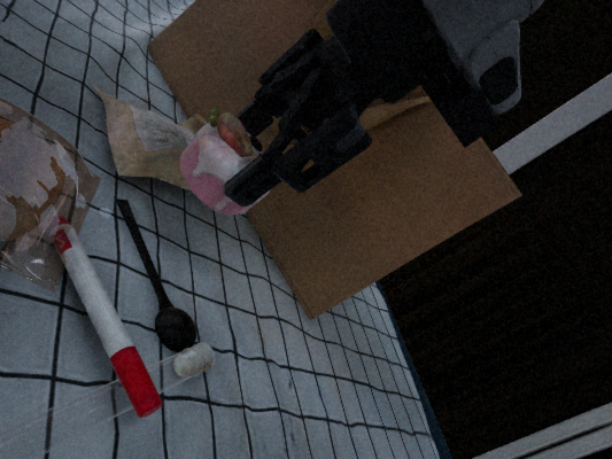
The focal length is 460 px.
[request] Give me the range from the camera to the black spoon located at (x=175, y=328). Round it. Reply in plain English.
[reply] The black spoon located at (x=175, y=328) is at a depth of 34 cm.
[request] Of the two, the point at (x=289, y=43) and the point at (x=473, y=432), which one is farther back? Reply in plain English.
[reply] Of the point at (x=289, y=43) and the point at (x=473, y=432), the one farther from the camera is the point at (x=473, y=432).
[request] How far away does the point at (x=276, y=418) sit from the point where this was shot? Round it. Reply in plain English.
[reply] From the viewpoint of this photo, the point at (x=276, y=418) is 38 cm away.
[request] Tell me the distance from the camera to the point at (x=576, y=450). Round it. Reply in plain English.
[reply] In this image, the depth of the point at (x=576, y=450) is roughly 76 cm.
